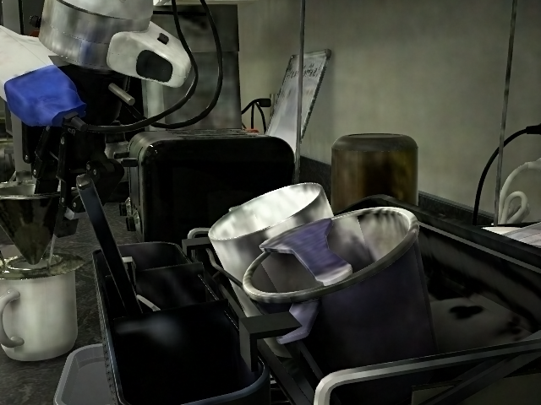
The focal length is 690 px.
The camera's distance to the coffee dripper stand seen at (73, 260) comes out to 72.6 centimeters.
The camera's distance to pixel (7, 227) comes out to 68.0 centimeters.
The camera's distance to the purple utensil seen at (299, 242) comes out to 36.7 centimeters.
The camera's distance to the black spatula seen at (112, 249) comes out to 31.1 centimeters.
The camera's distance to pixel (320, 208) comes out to 41.2 centimeters.
